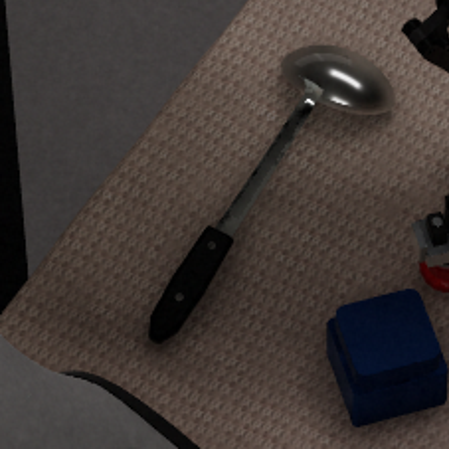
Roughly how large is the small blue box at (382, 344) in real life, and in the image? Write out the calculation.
True size ≈ 7.5 cm
Edges: (370, 298), (401, 414)
Apparent size = √((401 − 370)² + (414 − 298)²) = 120 px
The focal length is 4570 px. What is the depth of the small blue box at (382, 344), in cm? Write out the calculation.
Depth = focal length × true size ÷ apparent size = 4570 × 7.5 ÷ 120 = 285.6 cm
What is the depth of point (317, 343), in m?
2.849
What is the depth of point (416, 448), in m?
2.806
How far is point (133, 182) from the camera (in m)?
2.916
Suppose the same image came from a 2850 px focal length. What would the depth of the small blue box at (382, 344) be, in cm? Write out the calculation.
Depth = focal length × true size ÷ apparent size = 2850 × 7.5 ÷ 120 = 178.1 cm
